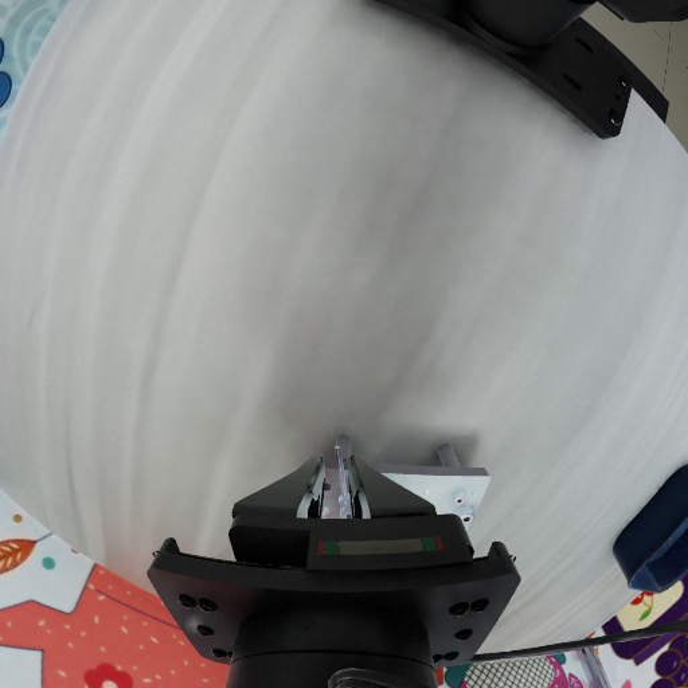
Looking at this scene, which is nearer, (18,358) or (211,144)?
(211,144)

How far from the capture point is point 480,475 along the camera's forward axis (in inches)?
7.25

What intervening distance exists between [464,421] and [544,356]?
0.071 meters

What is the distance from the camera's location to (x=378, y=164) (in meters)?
0.170

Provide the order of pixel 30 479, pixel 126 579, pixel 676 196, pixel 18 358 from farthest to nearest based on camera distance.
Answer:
pixel 126 579 > pixel 30 479 > pixel 18 358 > pixel 676 196

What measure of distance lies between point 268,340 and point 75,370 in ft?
0.554

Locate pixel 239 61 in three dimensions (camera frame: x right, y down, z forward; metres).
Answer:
(-0.063, -0.172, 0.149)

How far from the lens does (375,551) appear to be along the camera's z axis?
0.076 metres

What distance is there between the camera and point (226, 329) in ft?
0.653

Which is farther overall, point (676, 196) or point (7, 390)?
point (7, 390)

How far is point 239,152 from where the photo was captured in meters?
0.168

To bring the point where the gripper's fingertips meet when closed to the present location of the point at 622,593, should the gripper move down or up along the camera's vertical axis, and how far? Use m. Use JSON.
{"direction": "down", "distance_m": 0.363}

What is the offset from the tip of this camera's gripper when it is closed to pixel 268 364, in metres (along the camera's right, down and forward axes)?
(-0.044, -0.052, 0.035)

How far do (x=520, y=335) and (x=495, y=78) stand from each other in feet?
0.545

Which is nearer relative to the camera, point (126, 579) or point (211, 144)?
point (211, 144)

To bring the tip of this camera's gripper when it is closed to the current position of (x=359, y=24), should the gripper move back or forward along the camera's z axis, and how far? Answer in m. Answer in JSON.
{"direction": "back", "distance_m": 0.029}

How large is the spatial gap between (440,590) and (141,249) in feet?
0.748

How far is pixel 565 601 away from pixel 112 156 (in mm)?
690

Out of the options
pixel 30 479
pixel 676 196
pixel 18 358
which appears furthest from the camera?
pixel 30 479

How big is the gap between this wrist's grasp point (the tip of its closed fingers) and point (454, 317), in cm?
10.9

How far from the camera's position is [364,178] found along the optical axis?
0.172 m

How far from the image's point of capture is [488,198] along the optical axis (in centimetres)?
17.3

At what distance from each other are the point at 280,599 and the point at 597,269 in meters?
0.249

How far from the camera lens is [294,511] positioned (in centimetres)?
9.4

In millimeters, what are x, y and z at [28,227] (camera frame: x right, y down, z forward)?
(-251, -93, 176)

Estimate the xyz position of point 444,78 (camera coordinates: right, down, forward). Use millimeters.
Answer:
(59, -157, 151)

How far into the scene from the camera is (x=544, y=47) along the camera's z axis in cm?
11.5
